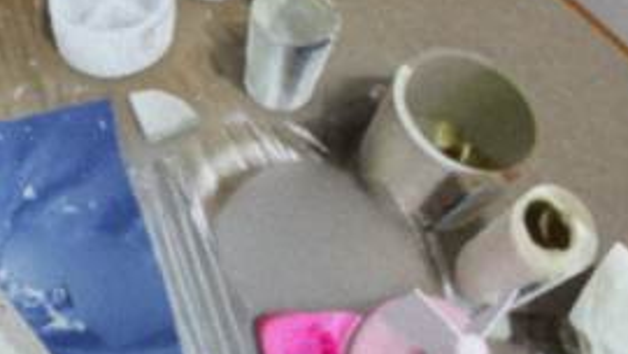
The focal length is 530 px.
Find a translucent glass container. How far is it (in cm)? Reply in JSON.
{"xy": [301, 26], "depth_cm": 35.6}
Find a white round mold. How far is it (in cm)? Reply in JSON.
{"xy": [91, 5], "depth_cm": 37.1}
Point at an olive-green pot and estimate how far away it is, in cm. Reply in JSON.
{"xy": [457, 171], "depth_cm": 26.7}
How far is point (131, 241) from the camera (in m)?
0.299
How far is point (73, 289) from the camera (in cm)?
27.8
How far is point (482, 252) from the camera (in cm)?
28.0
